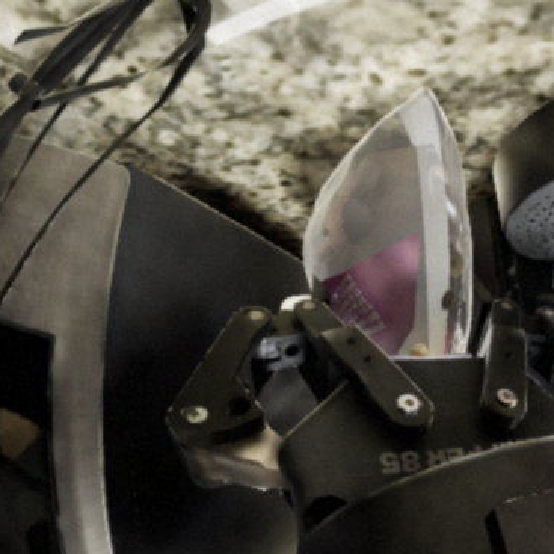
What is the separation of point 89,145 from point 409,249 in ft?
0.471

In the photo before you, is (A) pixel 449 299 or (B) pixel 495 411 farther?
(A) pixel 449 299

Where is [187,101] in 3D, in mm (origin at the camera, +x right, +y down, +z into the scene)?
(-34, -64, 116)

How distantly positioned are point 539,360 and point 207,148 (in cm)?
16.3

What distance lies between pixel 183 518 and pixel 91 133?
0.164 m

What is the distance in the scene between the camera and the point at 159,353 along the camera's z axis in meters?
0.122

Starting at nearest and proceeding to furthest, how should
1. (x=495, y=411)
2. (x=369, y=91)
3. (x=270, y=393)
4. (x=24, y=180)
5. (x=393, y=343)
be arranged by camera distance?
1. (x=495, y=411)
2. (x=24, y=180)
3. (x=369, y=91)
4. (x=393, y=343)
5. (x=270, y=393)

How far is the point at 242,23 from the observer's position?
0.083 meters

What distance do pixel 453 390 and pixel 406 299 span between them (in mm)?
47

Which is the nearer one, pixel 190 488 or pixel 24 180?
pixel 24 180

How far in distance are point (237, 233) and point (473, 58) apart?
0.129 meters

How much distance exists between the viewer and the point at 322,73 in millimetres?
102

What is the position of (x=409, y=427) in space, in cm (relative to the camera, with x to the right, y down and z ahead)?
(2.7, 3.2, 6.5)

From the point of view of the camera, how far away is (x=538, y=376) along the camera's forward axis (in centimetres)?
10.2

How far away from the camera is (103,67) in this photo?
3.74 inches

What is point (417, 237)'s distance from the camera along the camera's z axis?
11.4 centimetres

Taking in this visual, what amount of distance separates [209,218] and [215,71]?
0.224ft

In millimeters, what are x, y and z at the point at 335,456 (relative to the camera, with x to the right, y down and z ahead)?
(12, 38, 67)

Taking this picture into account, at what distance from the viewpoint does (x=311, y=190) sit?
18.1 cm

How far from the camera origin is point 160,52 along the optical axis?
0.092 metres

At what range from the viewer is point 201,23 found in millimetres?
72

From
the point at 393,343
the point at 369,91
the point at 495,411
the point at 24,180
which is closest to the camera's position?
the point at 495,411

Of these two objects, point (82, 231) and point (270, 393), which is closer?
point (82, 231)
